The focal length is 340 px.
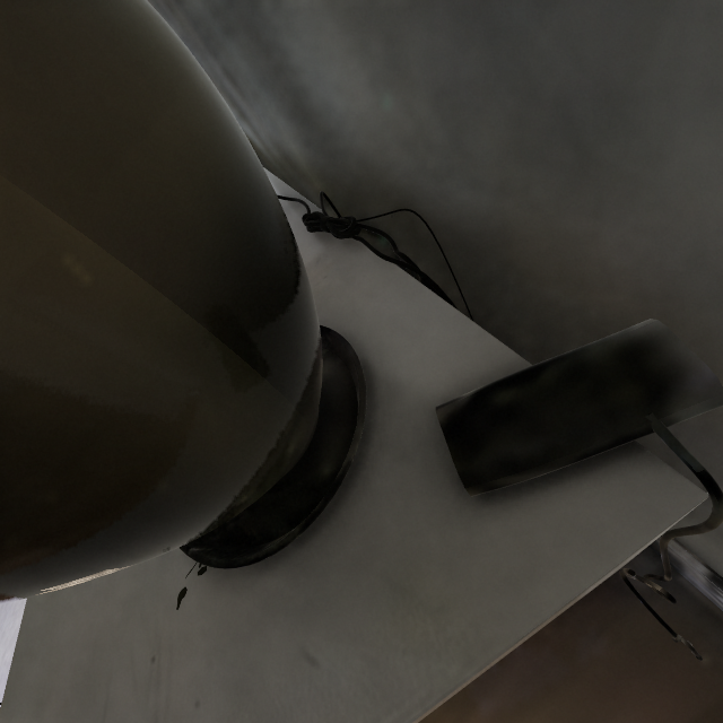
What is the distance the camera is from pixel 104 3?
79mm

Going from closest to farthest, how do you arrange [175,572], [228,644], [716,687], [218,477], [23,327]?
[23,327] < [218,477] < [228,644] < [175,572] < [716,687]

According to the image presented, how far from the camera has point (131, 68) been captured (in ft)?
0.259

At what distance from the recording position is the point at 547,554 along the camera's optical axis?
14.3 centimetres

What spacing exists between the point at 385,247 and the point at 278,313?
1.613 feet

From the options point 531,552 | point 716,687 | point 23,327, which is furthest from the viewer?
point 716,687

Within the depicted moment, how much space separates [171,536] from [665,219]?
251 mm

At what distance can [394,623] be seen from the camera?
0.517 feet

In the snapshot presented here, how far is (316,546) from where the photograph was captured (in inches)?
7.72

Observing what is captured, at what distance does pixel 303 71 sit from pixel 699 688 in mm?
931

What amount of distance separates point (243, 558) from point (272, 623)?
0.037 meters

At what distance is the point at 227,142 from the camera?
0.107 m

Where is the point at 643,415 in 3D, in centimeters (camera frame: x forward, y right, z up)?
(13.4, 11.3, -2.2)

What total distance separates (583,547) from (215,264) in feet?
0.572

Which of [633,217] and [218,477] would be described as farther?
[633,217]

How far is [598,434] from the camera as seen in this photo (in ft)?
0.453

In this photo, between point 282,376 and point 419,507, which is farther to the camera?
point 419,507

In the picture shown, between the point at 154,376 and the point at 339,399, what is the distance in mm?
161

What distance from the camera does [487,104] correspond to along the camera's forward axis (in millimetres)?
189

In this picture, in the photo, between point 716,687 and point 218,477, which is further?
point 716,687

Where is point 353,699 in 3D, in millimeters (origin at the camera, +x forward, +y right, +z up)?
(150, -4, -152)

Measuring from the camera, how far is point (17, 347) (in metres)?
0.064

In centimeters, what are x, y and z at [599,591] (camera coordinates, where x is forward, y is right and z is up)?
(56.5, 40.1, -38.7)
